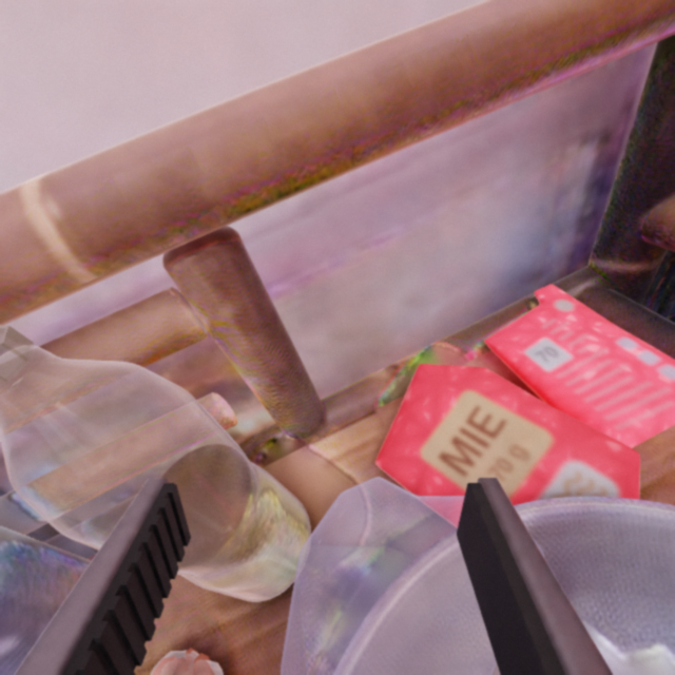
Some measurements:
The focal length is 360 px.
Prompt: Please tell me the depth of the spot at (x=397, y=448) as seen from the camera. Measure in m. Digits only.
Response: 0.290

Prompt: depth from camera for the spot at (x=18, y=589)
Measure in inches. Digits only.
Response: 8.6

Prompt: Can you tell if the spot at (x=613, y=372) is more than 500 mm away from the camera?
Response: nope

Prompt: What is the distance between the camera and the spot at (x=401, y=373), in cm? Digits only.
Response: 37.3

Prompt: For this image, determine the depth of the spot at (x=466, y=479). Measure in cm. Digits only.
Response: 25.6

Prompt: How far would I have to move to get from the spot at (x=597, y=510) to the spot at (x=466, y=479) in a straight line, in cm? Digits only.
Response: 7.8

